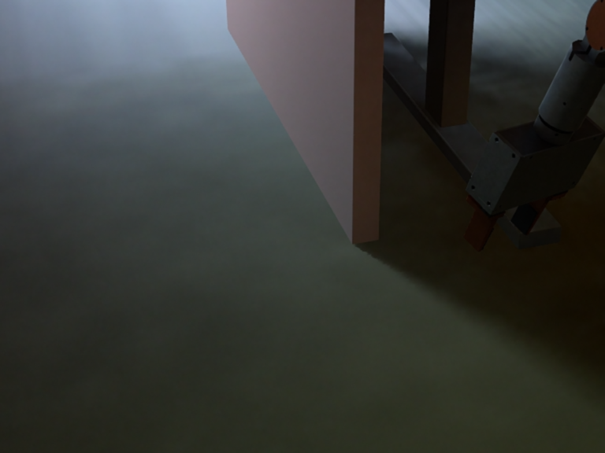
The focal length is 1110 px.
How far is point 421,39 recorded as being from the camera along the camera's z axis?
91.94 inches

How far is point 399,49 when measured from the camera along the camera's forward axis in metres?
2.223

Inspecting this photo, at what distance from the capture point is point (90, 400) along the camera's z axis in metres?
1.402

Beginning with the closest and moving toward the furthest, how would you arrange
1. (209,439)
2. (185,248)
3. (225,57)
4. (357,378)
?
(209,439) < (357,378) < (185,248) < (225,57)

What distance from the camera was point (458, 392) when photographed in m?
1.404

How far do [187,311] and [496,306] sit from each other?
0.435 meters

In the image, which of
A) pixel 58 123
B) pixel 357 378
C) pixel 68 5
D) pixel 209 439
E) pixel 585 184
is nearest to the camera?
pixel 209 439

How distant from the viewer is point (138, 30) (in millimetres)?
2403

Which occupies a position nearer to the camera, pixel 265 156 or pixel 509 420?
pixel 509 420

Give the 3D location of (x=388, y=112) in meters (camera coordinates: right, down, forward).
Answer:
(0.161, -0.213, 2.058)

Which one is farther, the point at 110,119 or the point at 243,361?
the point at 110,119

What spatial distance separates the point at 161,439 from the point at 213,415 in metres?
0.072

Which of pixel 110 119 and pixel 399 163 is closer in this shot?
pixel 399 163

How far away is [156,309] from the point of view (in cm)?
156.0

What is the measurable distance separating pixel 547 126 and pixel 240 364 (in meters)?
0.530

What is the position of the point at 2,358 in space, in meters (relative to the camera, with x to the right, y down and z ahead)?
(-0.400, 0.176, 1.475)

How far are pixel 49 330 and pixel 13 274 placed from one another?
0.158 m

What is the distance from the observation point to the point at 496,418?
1.363 meters

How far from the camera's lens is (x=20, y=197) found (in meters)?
1.824

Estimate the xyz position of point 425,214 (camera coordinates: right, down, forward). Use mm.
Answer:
(196, -19, 1758)

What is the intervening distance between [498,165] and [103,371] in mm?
602

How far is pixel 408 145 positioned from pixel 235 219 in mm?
373

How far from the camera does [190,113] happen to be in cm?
206.6
